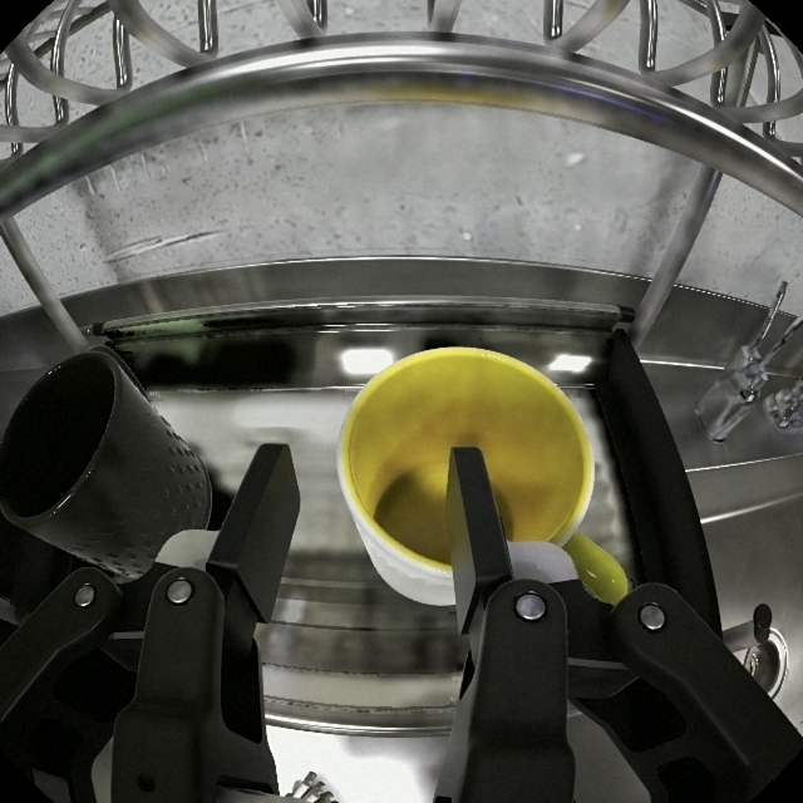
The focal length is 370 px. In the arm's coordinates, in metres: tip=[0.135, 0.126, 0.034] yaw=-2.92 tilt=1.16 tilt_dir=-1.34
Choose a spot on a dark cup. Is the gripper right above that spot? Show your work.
Dark cup: pixel (67, 451)
Going straight down, the gripper lands at: (387, 564)
Offset right in the image ≈ -0.198 m
Offset up in the image ≈ 0.031 m
Image right, in the arm's axes = (cos(yaw), sin(yaw)) = (cos(-2.92), sin(-2.92)) = (-0.976, -0.220)
Image up, in the arm's axes = (-sin(yaw), cos(yaw)) = (0.220, -0.976)
Move = offset right × image right + offset up × image up = -0.198 × (-0.976, -0.220) + 0.031 × (0.220, -0.976) = (0.200, 0.013) m
New position = tip + move = (0.135, 0.126) + (0.200, 0.013) = (0.335, 0.139) m
Distance to move = √(0.200² + 0.013²) = 0.200 m
Lined up (within 0.02 m)? 0.200 ≥ 0.02, so no
